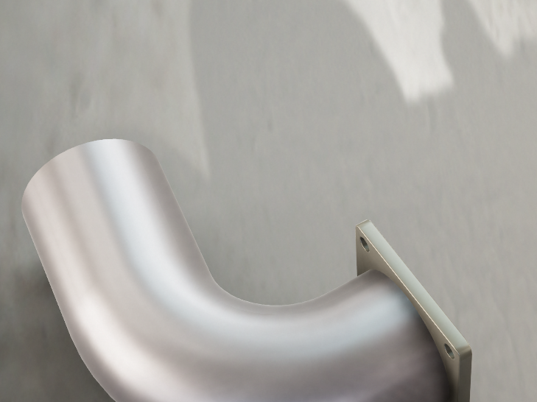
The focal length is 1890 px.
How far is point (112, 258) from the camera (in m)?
1.13
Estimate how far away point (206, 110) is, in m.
1.33
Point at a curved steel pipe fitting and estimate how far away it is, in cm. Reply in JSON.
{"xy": [125, 233], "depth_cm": 113.9}
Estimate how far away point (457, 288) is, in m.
1.24
